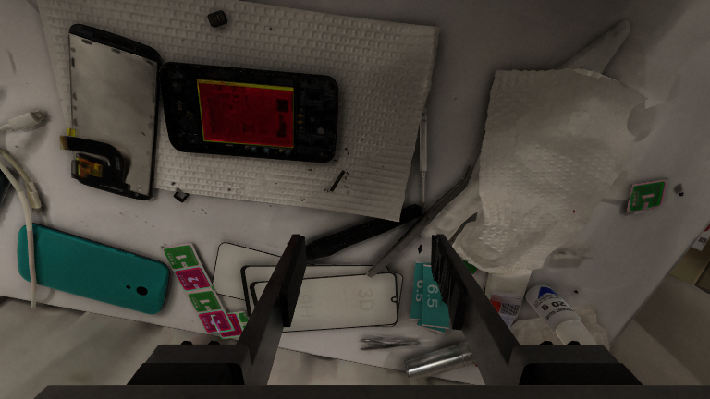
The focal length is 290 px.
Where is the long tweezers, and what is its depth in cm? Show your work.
Location: (427, 214)
Edges: (370, 277), (469, 173)
Size in pixels = sqrt((469 - 370)^2 + (277 - 173)^2) = 144 px
True size: about 13.8 cm
Depth = focal length * true size / size in pixels = 290 * 13.8 / 144 = 27.8 cm
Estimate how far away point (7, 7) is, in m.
0.221
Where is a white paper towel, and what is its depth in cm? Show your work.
Location: (569, 154)
Edges: (526, 268), (575, 69)
Size in pixels = sqrt((575 - 526)^2 + (268 - 69)^2) = 205 px
True size: about 18.9 cm
Depth = focal length * true size / size in pixels = 290 * 18.9 / 205 = 26.7 cm
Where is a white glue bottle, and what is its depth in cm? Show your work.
Location: (538, 300)
Edges: (530, 288), (563, 321)
Size in pixels = sqrt((563 - 530)^2 + (321 - 288)^2) = 47 px
True size: about 4.6 cm
Depth = focal length * true size / size in pixels = 290 * 4.6 / 47 = 28.4 cm
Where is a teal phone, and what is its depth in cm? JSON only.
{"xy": [145, 281], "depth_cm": 30.2}
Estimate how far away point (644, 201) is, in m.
0.279
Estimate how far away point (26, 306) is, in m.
0.328
